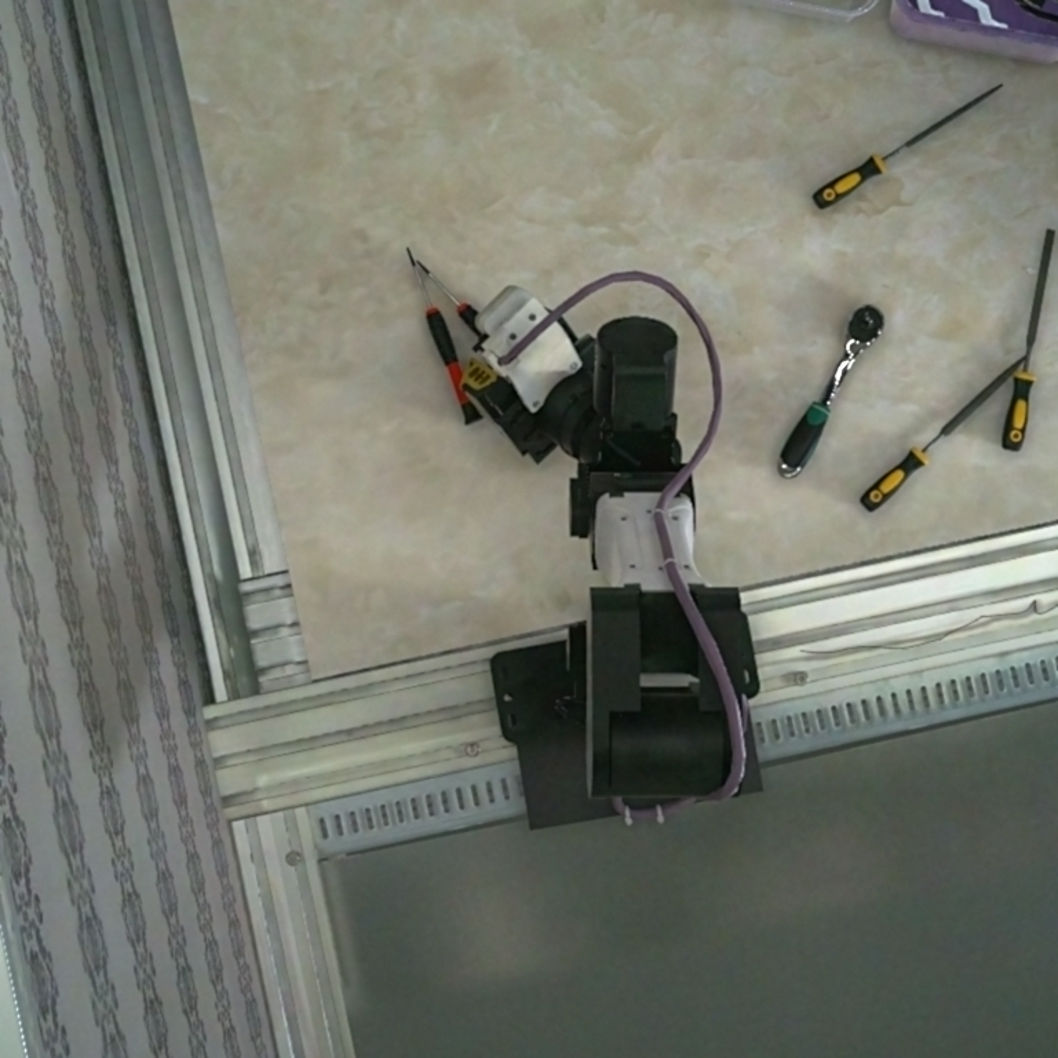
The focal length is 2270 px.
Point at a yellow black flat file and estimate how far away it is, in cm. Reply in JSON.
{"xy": [1010, 427], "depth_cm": 174.6}
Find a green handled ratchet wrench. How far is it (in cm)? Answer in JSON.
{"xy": [871, 317], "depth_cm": 174.0}
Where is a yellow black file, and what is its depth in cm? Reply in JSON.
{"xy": [890, 480], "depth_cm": 174.2}
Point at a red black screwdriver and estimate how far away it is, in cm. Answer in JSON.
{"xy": [451, 354], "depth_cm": 174.5}
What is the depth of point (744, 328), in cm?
176.3
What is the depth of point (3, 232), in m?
1.312
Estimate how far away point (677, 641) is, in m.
1.375
